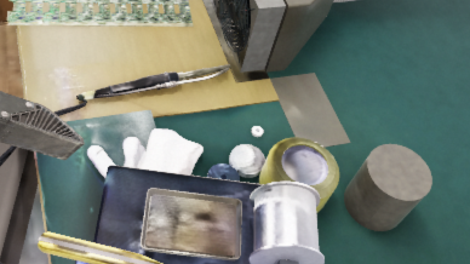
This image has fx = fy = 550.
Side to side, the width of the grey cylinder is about 7.6 centimeters.
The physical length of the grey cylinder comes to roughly 10.9 centimeters.
